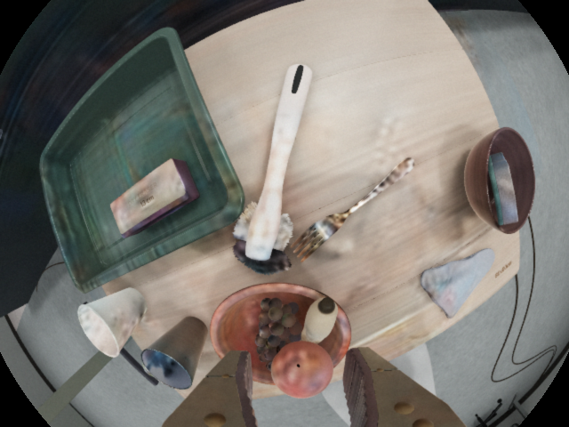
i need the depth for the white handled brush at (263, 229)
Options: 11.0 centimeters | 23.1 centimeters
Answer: 23.1 centimeters
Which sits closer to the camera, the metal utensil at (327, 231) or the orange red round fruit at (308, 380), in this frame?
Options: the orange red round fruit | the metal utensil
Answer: the orange red round fruit
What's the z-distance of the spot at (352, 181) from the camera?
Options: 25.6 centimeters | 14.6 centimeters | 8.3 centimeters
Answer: 25.6 centimeters
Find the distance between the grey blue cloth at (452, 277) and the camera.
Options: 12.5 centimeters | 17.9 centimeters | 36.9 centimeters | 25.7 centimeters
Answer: 25.7 centimeters
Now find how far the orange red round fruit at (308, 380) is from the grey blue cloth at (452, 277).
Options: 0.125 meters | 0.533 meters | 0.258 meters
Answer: 0.258 meters
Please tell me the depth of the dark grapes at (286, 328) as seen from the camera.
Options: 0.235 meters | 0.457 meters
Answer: 0.235 meters
